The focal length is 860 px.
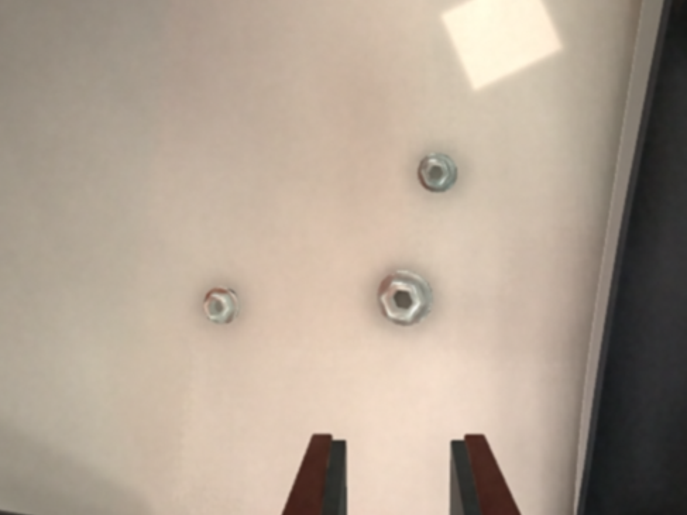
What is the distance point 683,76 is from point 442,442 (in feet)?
0.471

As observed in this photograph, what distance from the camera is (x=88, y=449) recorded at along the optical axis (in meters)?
0.327

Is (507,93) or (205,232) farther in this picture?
(205,232)

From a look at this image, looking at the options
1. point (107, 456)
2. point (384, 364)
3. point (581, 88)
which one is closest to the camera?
point (581, 88)

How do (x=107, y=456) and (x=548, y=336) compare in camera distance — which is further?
(x=107, y=456)

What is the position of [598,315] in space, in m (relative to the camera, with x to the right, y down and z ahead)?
(0.076, 0.017, 0.252)

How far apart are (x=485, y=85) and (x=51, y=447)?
8.23 inches

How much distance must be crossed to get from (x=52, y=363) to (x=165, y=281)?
55 millimetres

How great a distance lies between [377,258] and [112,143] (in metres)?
0.107

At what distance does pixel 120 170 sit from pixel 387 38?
0.356 feet

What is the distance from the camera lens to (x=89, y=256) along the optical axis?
0.322 m

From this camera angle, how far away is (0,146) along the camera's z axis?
0.327 meters

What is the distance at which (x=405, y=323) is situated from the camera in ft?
0.963

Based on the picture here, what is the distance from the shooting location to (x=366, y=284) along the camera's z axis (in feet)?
0.978

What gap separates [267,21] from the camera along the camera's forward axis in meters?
0.300

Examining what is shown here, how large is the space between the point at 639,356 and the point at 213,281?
14.9 cm

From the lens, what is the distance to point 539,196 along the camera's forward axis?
28.2 cm

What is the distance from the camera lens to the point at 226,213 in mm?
308

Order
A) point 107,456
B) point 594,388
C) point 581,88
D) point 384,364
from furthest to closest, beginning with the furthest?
point 107,456 → point 384,364 → point 581,88 → point 594,388

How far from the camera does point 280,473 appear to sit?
31.0cm

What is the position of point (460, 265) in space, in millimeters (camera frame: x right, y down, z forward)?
(40, 3, 290)

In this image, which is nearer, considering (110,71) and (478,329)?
(478,329)

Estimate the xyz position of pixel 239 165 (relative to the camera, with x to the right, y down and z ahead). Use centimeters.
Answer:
(-3.7, -3.3, 30.6)
